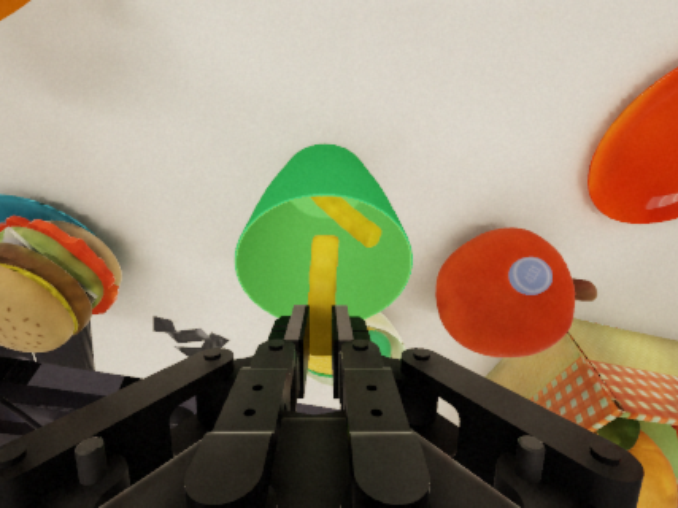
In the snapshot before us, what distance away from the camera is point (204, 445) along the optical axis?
0.063m

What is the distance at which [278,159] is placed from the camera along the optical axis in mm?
213

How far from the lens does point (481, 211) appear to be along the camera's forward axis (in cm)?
24.0

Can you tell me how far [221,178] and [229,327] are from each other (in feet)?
0.464

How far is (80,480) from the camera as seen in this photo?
0.239 feet

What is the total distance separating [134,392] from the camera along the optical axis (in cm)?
9.1

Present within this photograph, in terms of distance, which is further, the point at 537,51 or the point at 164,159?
the point at 164,159

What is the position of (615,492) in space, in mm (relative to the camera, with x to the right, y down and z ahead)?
(50, 43, 68)

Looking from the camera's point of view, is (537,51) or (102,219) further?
(102,219)

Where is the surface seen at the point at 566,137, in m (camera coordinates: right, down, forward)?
(0.127, -0.066, 0.209)

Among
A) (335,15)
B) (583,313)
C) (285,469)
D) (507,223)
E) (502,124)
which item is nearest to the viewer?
(285,469)

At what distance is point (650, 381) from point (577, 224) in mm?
115

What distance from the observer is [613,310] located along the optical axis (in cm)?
30.4

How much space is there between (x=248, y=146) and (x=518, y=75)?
0.480 feet

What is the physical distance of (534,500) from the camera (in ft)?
0.234

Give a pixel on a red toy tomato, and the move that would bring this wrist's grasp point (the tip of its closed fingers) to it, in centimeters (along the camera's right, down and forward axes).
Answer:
[502,275], offset (9.7, -2.1, 4.9)

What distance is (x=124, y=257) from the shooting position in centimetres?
25.8

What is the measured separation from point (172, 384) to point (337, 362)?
0.172ft
